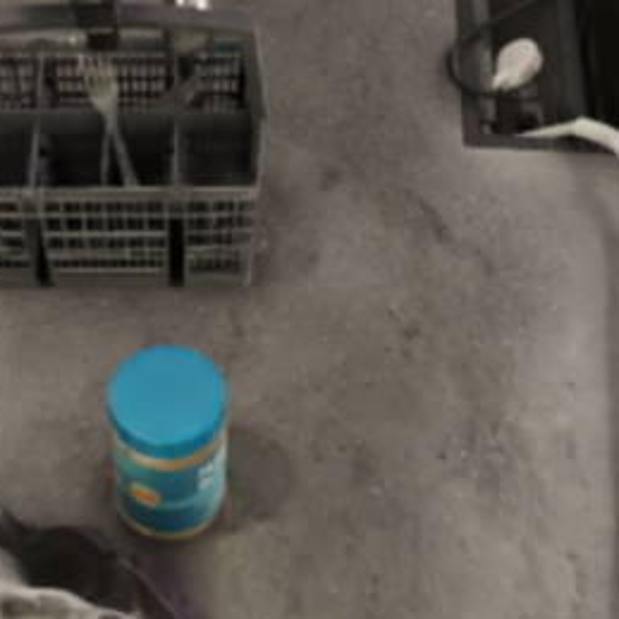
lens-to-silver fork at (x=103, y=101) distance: 110 cm
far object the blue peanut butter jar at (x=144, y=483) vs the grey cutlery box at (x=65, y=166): the grey cutlery box
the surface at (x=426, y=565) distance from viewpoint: 105 cm
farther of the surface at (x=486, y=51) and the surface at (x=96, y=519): the surface at (x=486, y=51)
